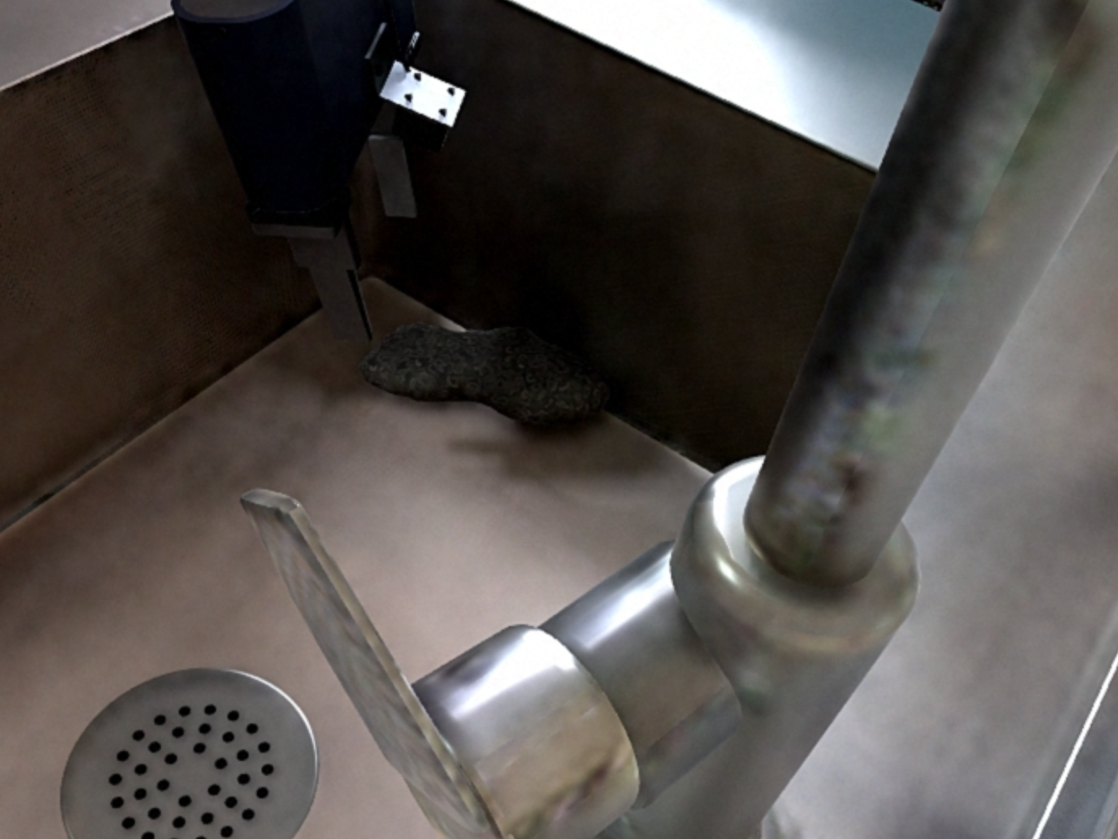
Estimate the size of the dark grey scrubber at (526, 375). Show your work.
Physical size ~ 14.0 cm
Endpoints: (378, 346), (609, 392)
Apparent size = sqrt((609 - 378)**2 + (392 - 346)**2) = 236 px
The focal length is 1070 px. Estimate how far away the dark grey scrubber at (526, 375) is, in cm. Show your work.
Depth = focal length * physical size / apparent size = 1070 * 14.0 / 236 = 63.5 cm
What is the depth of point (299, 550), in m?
0.148
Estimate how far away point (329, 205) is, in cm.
46.0
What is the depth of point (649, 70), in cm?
50.5
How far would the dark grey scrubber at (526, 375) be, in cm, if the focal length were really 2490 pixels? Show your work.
Depth = focal length * physical size / apparent size = 2490 * 14.0 / 236 = 147.7 cm
